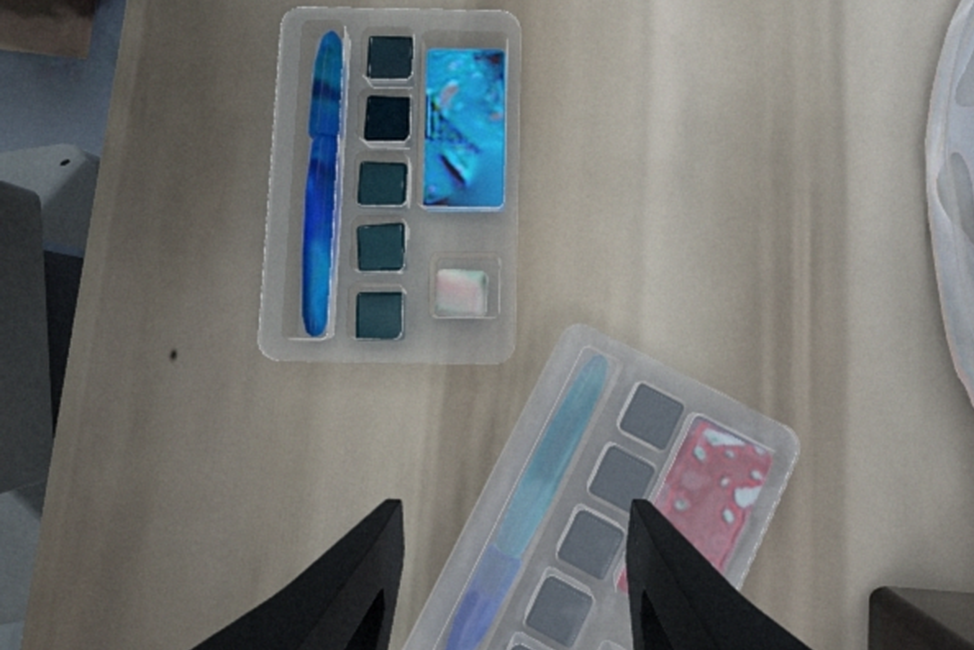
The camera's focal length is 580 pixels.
Does the direction the gripper faces take it within 5 cm of the blue patterned rectangle at <476, 117>? (yes/no) -> No
In image terms, is the pastel square candy at <451, 299> left of the end effector? (yes/no) -> Yes
Is the dark teal square block at <376, 248> less than 30 cm away from the gripper tips or not? (yes/no) -> Yes
Would a 30 cm advance of the TCP along its approach vector fall short of the blue patterned rectangle at <476, 117>? (yes/no) -> No
Does the ray from the fingers go within 4.6 cm of the surface at <374, 120>? (yes/no) -> No
